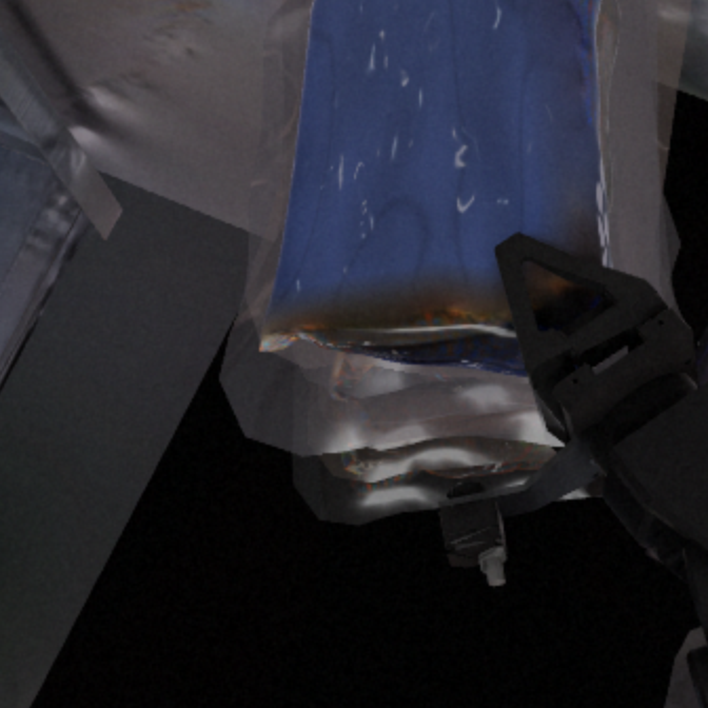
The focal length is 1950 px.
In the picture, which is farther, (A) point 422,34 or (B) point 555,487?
(A) point 422,34

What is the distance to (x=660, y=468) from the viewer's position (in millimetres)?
814

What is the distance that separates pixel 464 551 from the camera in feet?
2.786

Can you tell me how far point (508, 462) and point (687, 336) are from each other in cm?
35.8

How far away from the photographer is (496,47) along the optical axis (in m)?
0.947

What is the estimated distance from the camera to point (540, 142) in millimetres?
915

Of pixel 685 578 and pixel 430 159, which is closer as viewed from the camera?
pixel 685 578

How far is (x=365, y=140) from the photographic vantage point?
0.938m

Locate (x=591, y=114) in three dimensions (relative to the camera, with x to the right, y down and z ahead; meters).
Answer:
(0.112, -0.113, 0.917)

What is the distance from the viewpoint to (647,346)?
2.710ft

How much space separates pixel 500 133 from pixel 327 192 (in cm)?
8.7

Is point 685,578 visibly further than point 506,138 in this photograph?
No

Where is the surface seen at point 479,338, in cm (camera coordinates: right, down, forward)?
(5.7, -0.7, 88.5)

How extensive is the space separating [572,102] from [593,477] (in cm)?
18.0

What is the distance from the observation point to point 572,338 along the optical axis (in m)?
0.844

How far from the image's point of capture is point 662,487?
2.659ft

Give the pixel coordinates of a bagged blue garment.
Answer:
(473, 112)

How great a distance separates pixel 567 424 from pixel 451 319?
7.9 cm
